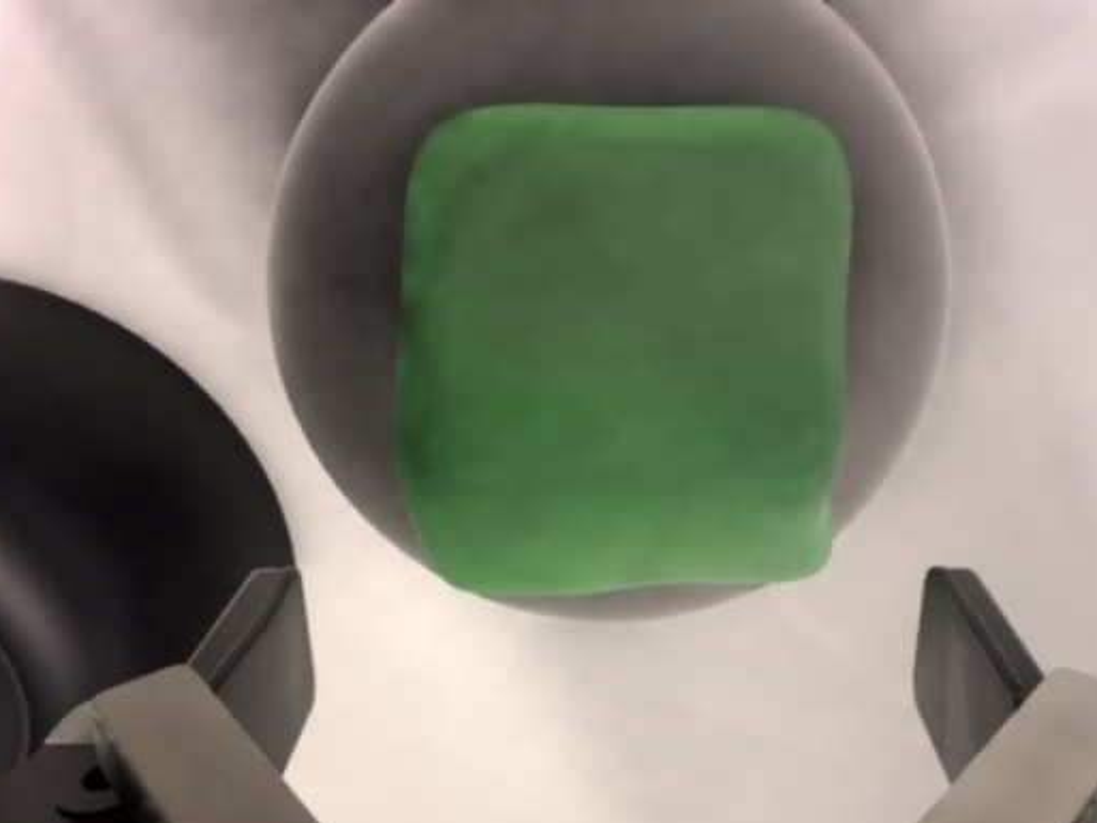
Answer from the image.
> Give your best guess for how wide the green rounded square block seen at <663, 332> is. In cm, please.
7.4 centimetres
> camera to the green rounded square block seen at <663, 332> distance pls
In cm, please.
18.6 centimetres
